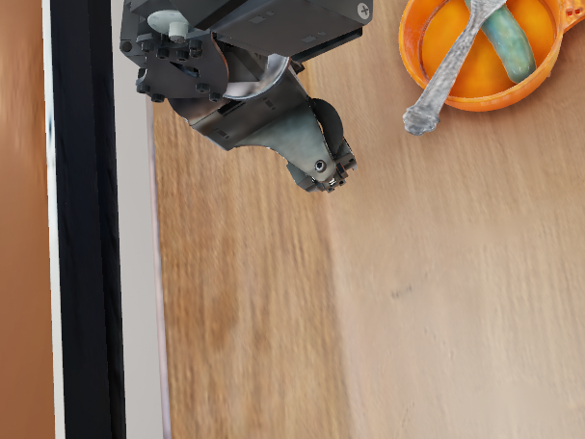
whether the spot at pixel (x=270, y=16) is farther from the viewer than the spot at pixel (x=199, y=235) No
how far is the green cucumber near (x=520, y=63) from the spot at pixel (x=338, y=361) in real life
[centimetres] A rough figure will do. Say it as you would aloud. Twenty centimetres
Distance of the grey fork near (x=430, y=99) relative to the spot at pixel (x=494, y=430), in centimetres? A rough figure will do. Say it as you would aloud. Eighteen centimetres
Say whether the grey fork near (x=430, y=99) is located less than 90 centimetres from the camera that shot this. Yes
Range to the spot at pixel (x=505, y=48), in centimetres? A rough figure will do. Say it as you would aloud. Forty centimetres
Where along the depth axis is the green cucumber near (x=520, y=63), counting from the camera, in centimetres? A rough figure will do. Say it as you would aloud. Thirty-nine centimetres
